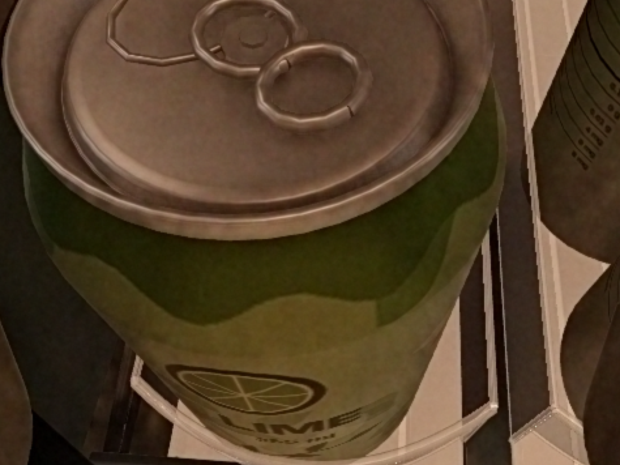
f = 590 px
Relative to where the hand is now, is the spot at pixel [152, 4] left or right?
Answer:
left
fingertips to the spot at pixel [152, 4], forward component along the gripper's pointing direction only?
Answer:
about 8 mm
